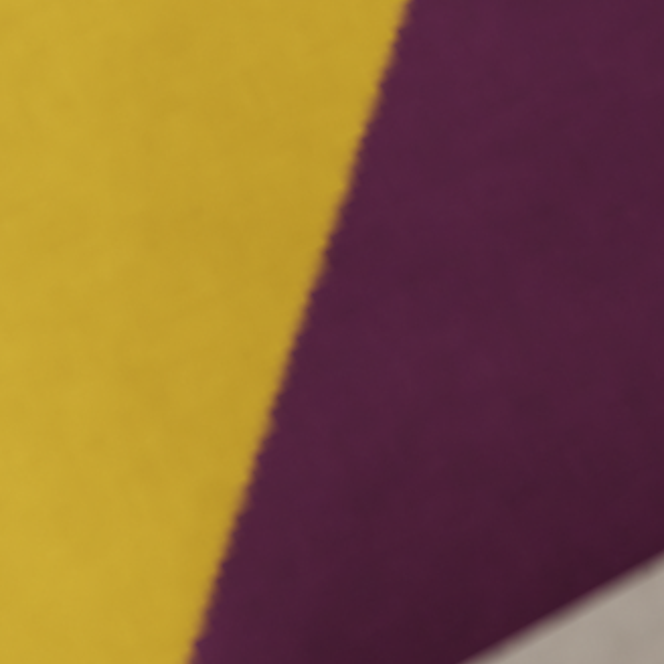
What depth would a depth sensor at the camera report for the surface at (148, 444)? Roughly 13.9 cm.
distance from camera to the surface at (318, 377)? It's roughly 13.9 cm from the lens.
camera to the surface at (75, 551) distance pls It's about 13.7 cm away.
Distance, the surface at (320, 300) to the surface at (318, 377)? The distance is about 0.7 cm.
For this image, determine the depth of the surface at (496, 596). The depth is 13.5 cm.
